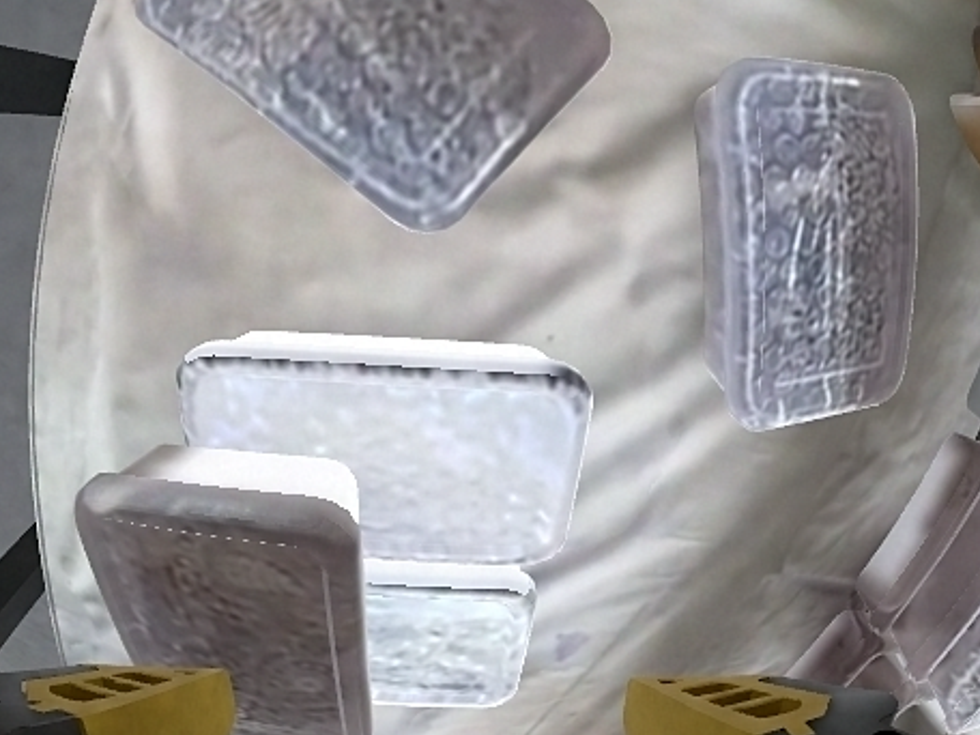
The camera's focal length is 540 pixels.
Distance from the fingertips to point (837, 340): 18.6 centimetres.
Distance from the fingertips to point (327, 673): 5.9 centimetres.
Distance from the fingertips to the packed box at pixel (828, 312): 18.4 centimetres.
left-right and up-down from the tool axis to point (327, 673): Left: 3.4 centimetres and down: 1.6 centimetres.
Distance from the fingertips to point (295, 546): 5.5 centimetres.
